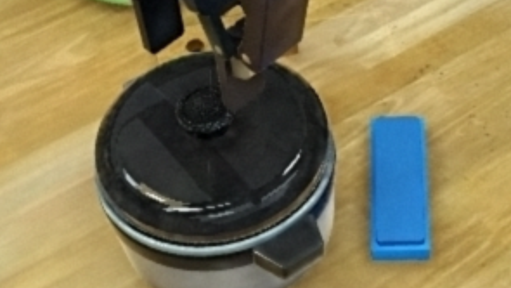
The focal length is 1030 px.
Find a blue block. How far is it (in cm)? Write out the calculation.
Position in the image: (392, 202)
Edge pixels: (370, 188), (427, 188)
Span in the image = 427 - 370 = 57 px
Real span ≈ 3.2 cm
Depth = focal length × real span / span in the image = 1030 × 3.2 / 57 = 57.8 cm
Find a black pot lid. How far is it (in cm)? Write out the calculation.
Position in the image: (236, 163)
Edge pixels: (97, 130), (325, 167)
Span in the image = √((325 - 97)² + (167 - 130)²) = 231 px
Real span ≈ 12.0 cm
Depth = focal length × real span / span in the image = 1030 × 12.0 / 231 = 53.5 cm
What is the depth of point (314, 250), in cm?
50.1
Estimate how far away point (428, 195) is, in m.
0.593
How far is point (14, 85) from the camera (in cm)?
66.2
